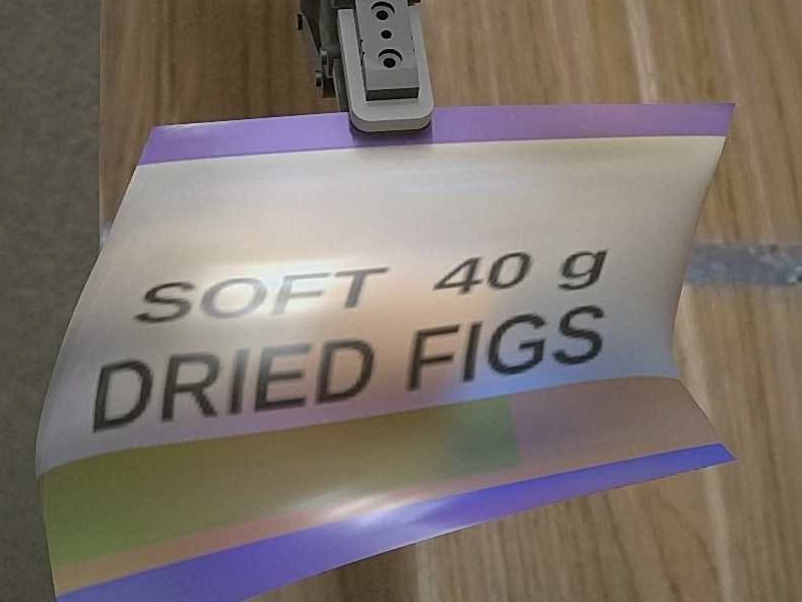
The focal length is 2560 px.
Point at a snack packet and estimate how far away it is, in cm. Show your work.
Location: (350, 281)
Endpoints: (55, 365), (673, 341)
Span in pixels = sqrt((673 - 55)^2 + (365 - 341)^2) = 618 px
Physical span: about 15.4 cm
Distance from the camera = focal length * physical span / span in pixels = 2560 * 15.4 / 618 = 63.8 cm
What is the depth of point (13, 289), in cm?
202.0
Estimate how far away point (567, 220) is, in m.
0.64
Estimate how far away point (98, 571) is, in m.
0.62
